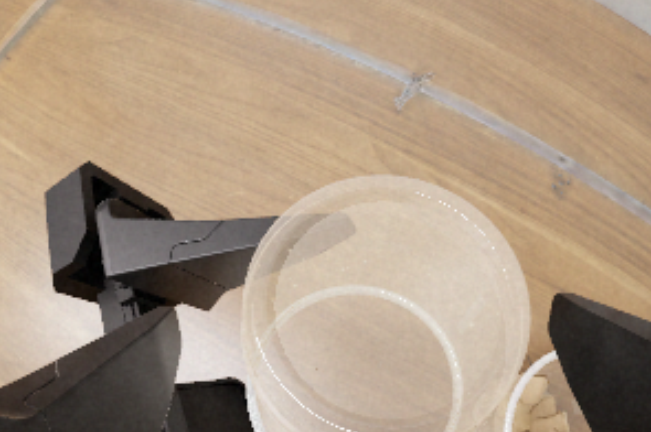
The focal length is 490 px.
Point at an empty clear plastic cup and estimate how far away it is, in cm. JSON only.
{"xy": [338, 292], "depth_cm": 10.1}
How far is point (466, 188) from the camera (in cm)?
42.0
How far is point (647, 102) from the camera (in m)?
0.455
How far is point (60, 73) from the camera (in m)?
0.447
